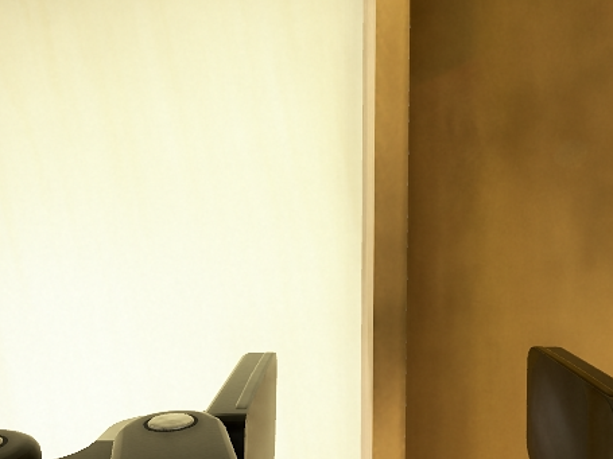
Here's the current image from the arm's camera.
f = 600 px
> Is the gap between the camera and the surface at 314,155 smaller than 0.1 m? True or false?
false
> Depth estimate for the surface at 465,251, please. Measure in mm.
The camera is 160 mm from the surface at 465,251.
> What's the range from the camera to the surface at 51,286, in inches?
Looks like 6.8 in.
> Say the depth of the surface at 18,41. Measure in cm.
It's about 17.0 cm away.
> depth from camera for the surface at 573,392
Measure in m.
Depth: 0.088 m.
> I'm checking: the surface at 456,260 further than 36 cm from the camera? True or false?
false
